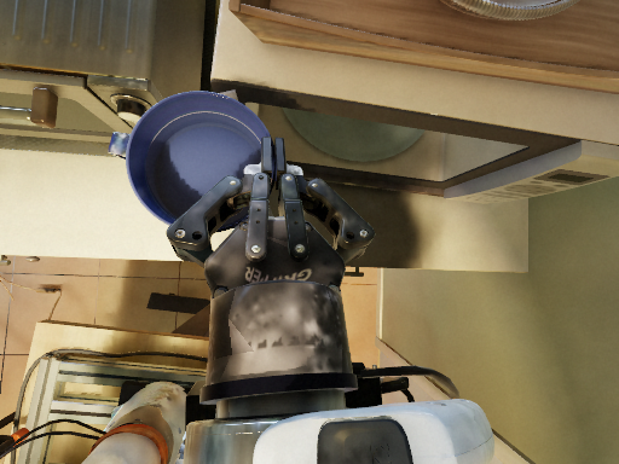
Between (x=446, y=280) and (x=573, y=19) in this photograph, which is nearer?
(x=573, y=19)

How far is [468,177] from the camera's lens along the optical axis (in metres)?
0.537

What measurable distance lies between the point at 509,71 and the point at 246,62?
10.84 inches

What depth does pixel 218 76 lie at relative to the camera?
0.306m

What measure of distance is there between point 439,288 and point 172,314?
1.185 m

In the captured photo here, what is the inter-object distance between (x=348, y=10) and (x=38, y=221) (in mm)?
621

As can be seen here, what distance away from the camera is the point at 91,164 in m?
0.571

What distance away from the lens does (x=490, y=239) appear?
667mm

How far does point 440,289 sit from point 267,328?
3.294 feet

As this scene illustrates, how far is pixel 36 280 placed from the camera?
138.1 centimetres

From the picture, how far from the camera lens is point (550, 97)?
1.167 ft

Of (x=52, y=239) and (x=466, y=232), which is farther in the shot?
(x=466, y=232)

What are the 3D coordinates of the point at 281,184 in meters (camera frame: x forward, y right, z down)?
(0.208, -0.019, -0.033)

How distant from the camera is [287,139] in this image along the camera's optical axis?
561mm

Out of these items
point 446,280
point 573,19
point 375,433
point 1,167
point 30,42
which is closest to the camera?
point 375,433

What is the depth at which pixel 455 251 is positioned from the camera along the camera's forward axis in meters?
0.655

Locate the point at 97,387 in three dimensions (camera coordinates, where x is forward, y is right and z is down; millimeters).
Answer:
(686, -478, 350)

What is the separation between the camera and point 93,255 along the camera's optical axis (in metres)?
0.563

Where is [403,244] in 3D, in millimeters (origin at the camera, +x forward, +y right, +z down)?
(641, 197, 27)

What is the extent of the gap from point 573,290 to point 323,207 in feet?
2.000

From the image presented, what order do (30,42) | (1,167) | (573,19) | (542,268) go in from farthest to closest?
(542,268), (1,167), (573,19), (30,42)

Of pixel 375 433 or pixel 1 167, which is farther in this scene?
pixel 1 167

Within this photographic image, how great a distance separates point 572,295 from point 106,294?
1672 millimetres
